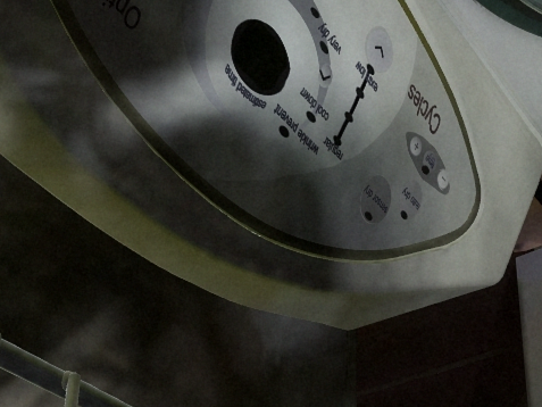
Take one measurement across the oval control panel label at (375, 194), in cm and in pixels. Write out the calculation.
Physical size ≈ 2.2 cm
Edges: (375, 175), (375, 223)
Size in the image = 223 - 175 = 48 px
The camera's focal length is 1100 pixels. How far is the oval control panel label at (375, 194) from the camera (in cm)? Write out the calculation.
Depth = focal length · physical size / size in the image = 1100 · 2.2 / 48 = 50.4 cm
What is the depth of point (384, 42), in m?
0.492
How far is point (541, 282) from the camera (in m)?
1.986
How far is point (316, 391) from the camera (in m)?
0.994
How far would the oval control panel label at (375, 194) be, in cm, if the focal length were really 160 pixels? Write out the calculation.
Depth = focal length · physical size / size in the image = 160 · 2.2 / 48 = 7.3 cm
